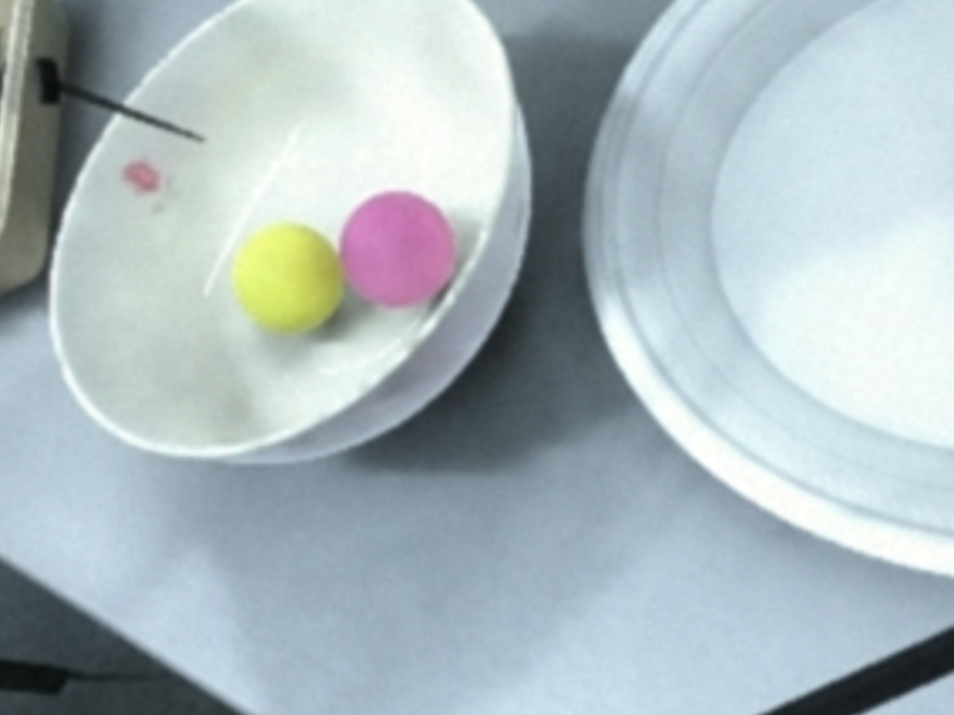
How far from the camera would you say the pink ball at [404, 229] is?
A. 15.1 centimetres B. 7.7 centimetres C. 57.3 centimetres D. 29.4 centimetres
D. 29.4 centimetres
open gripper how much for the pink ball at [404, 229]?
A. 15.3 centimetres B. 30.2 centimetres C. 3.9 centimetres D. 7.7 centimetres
C. 3.9 centimetres
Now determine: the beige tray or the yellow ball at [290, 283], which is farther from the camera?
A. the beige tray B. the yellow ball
A. the beige tray
